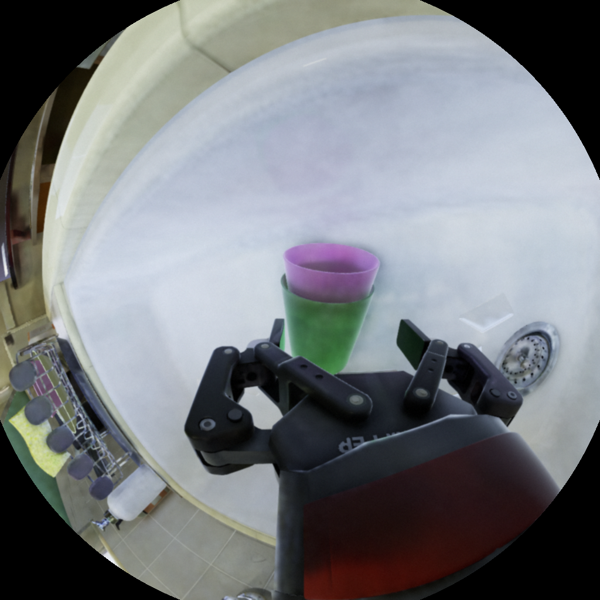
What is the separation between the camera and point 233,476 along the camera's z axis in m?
0.35

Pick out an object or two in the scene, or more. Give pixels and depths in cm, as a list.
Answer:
- white soap pump bottle [140,494]: 23.0 cm
- sink drain strainer [521,354]: 17.4 cm
- dish rack [84,423]: 22.8 cm

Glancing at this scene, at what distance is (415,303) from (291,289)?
123 millimetres

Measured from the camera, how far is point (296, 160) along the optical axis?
0.09 m

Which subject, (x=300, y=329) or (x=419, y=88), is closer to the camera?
(x=419, y=88)

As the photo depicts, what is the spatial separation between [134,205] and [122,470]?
771 mm

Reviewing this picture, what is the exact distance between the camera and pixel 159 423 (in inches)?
12.18

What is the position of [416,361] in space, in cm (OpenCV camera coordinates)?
(7.5, 3.9, 12.5)

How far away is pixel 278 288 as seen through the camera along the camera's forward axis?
0.804 feet

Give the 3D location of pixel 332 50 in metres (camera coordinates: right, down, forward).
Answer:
(0.009, -0.068, 0.032)

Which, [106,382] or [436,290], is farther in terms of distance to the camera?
[106,382]

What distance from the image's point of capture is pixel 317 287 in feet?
0.48

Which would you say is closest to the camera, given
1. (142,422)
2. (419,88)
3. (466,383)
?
(419,88)

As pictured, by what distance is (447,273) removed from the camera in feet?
0.58

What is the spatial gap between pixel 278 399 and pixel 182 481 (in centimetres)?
45.2

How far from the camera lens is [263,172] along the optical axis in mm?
93

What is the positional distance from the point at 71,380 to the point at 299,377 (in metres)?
1.29

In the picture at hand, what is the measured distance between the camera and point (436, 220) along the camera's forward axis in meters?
0.16
